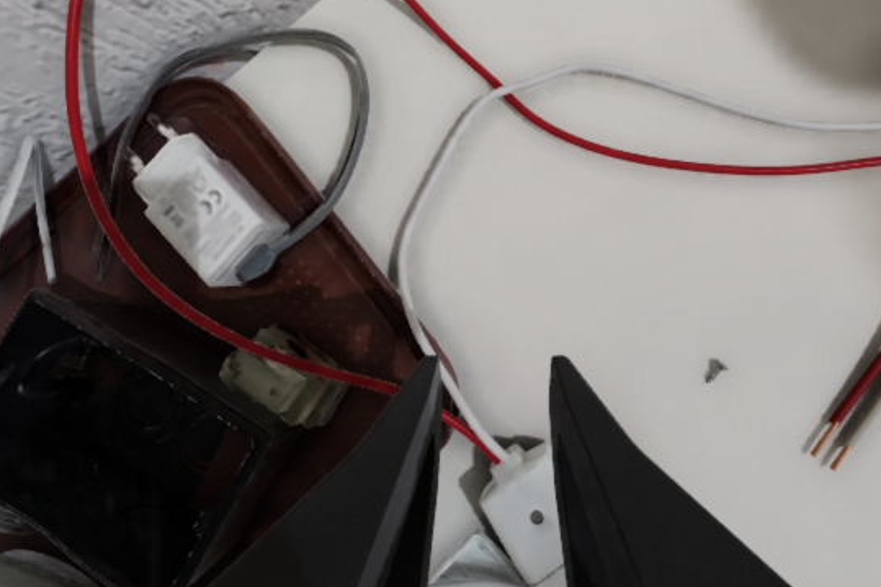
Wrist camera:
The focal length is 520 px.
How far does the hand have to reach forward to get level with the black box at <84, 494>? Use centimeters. It's 3.3 centimeters.
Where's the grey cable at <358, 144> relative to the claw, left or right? I'd say left.
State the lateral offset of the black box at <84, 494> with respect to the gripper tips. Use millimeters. I'd say 145 millimeters left.
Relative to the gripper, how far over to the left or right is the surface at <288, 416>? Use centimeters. Should be 7.1 centimeters left.
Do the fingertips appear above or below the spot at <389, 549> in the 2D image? The fingertips appear above the spot at <389, 549> in the 2D image.
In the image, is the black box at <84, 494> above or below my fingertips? The black box at <84, 494> appears below the fingertips in the image.
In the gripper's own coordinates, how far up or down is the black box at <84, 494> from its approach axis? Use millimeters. You'd move 92 millimeters down.
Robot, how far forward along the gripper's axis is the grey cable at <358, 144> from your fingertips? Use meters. Roughly 0.110 meters.
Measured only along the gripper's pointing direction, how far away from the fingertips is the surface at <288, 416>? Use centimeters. 4.4 centimeters ahead.
